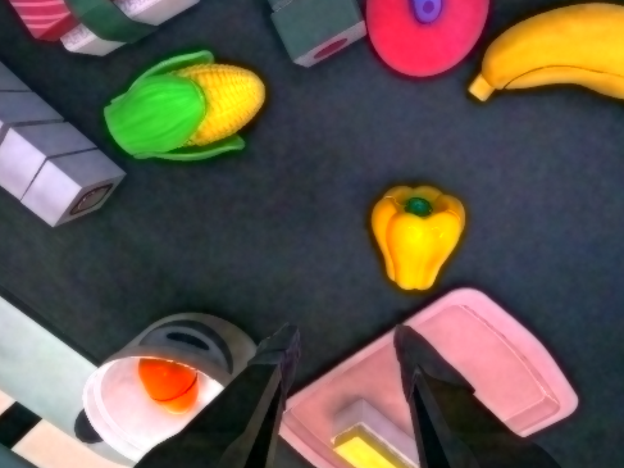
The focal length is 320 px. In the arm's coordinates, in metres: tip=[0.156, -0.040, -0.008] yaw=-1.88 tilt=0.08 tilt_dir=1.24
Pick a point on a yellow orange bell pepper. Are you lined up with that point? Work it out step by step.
Yellow orange bell pepper: pixel (402, 246)
Spot straight below the gripper: (355, 249)
Offset right in the image ≈ 0.027 m
Offset up in the image ≈ 0.025 m
Image right, in the arm's axes = (cos(yaw), sin(yaw)) = (cos(-1.88), sin(-1.88)) = (-0.304, -0.953)
Image up, in the arm's axes = (-sin(yaw), cos(yaw)) = (0.953, -0.304)
Move = offset right · image right + offset up · image up = 0.027 · (-0.304, -0.953) + 0.025 · (0.953, -0.304) = (0.016, -0.033) m
Goal = tip + move = (0.156, -0.040) + (0.016, -0.033) = (0.172, -0.073) m
Length of the move = √(0.016² + (-0.033)²) = 0.037 m
Lined up (within 0.02 m)? 0.037 ≥ 0.02, so no
